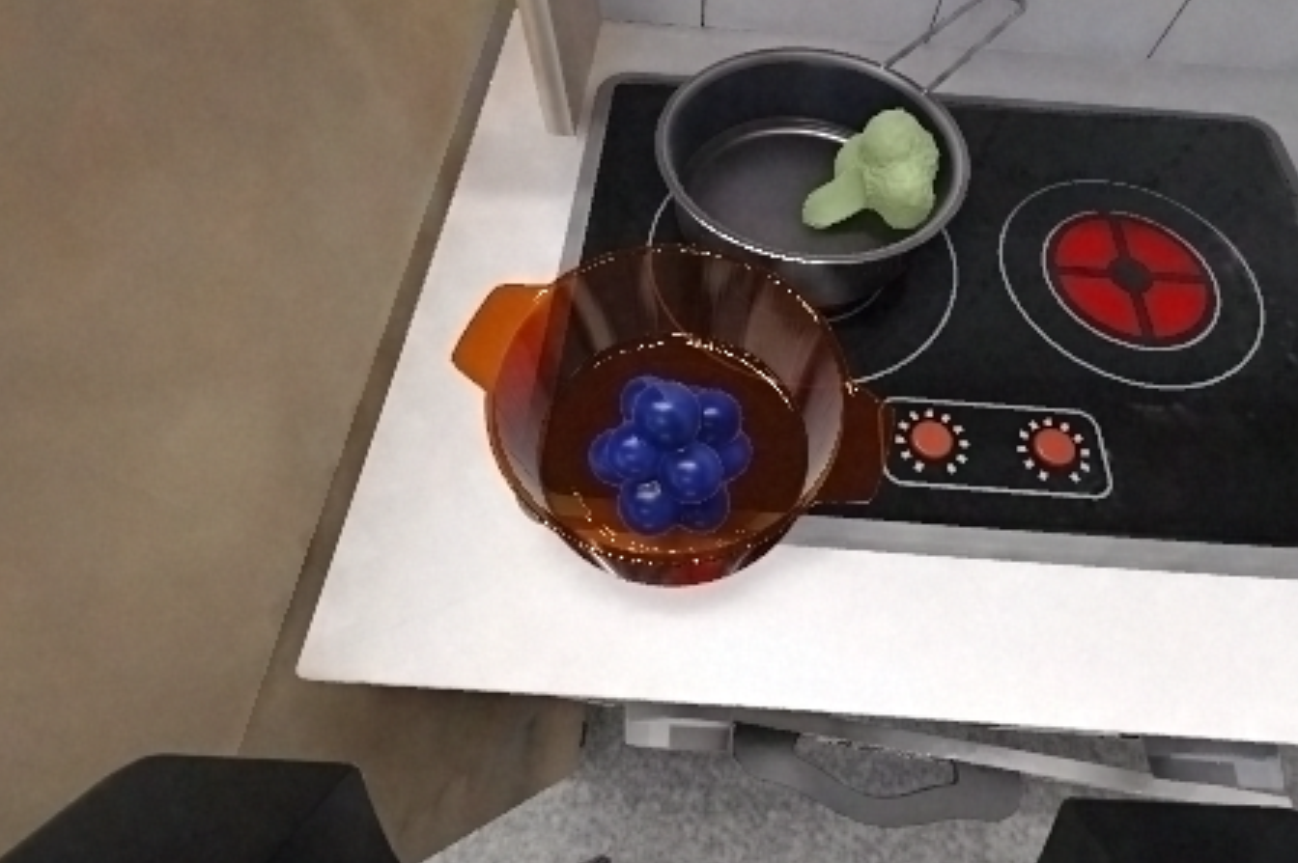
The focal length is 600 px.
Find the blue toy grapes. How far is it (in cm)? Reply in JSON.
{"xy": [679, 482], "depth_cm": 14.4}
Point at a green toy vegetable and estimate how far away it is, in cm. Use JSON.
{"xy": [896, 152], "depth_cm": 18.7}
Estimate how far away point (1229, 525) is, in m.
0.171
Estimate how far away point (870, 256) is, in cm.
17.0
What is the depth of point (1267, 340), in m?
0.198
